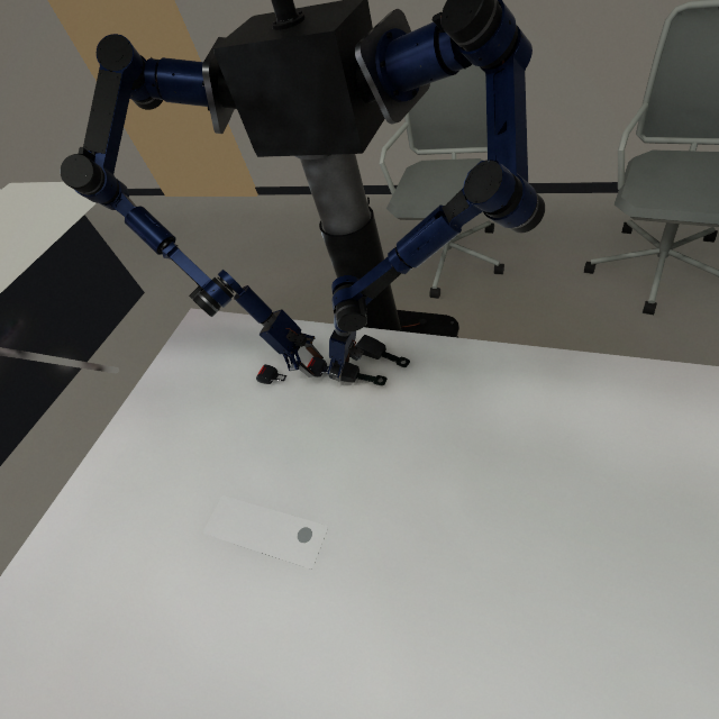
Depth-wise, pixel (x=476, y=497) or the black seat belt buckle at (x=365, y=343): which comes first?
Checking pixel (x=476, y=497) against the black seat belt buckle at (x=365, y=343), the one with less depth is pixel (x=476, y=497).
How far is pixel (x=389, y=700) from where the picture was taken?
Pixel (x=389, y=700) sits 32.6 inches from the camera.
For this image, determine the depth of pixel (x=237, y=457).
Relative to the camera, pixel (x=237, y=457) sits at a depth of 48.1 inches.
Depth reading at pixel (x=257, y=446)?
The distance between the lens and pixel (x=257, y=446) is 48.4 inches.
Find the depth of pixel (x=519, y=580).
Looking through the camera, pixel (x=519, y=580) is about 35.4 inches away.
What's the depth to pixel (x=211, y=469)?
Judging by eye, pixel (x=211, y=469) is 48.0 inches from the camera.
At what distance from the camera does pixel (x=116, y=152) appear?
Pixel (x=116, y=152) is at a depth of 43.2 inches.
